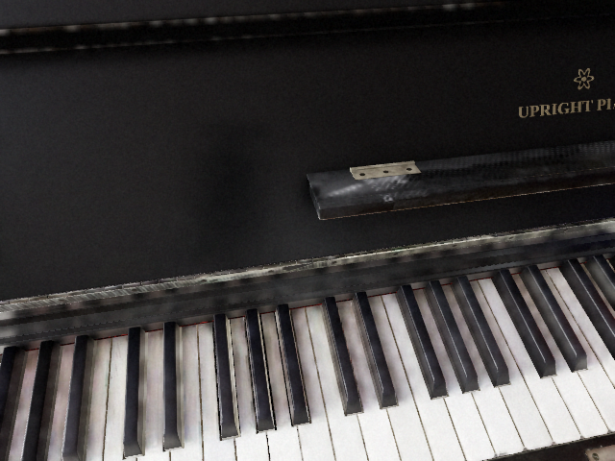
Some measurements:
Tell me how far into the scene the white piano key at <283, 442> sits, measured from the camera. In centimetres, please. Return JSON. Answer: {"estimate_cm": 32.9}
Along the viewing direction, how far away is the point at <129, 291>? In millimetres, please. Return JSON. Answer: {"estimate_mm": 329}
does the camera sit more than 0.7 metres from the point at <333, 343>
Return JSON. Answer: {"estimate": false}
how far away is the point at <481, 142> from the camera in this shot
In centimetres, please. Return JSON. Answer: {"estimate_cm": 34.6}
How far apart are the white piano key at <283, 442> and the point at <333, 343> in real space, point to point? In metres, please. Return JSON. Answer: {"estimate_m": 0.083}
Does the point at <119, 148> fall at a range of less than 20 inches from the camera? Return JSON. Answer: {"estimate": true}
